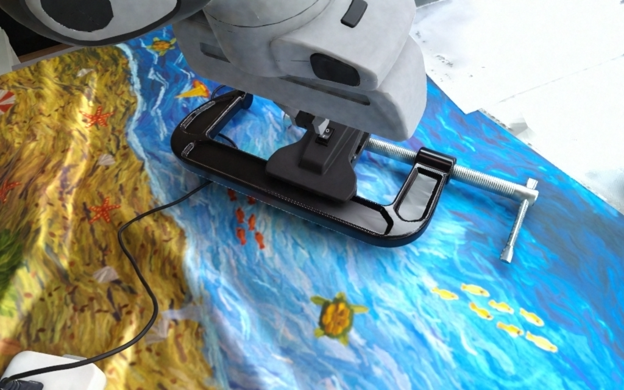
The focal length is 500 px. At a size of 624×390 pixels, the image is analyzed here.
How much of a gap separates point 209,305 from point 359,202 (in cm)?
17.0

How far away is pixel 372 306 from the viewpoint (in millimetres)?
452

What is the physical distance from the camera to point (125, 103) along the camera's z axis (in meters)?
0.639

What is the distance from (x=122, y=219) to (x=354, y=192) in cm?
24.0

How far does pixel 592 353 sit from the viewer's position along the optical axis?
417 millimetres

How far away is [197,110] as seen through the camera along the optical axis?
1.903ft

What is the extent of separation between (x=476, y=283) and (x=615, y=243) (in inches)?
5.69

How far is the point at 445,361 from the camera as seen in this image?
1.371 feet

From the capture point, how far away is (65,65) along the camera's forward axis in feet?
2.279

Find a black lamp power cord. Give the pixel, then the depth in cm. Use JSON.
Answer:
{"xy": [138, 270], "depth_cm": 46.1}

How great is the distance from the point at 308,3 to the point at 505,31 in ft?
1.642

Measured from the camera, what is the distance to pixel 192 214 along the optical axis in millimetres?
525

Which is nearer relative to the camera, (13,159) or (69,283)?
(69,283)

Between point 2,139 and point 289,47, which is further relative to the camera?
point 2,139

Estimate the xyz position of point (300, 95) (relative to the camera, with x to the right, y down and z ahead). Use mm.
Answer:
(-9, -75, 380)

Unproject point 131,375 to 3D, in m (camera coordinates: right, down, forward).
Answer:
(-0.151, 0.151, 0.422)

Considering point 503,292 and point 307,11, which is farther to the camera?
point 503,292

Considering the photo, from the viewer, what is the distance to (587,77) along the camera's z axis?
2.061 feet

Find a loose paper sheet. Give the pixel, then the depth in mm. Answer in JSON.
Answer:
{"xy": [598, 173], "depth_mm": 534}
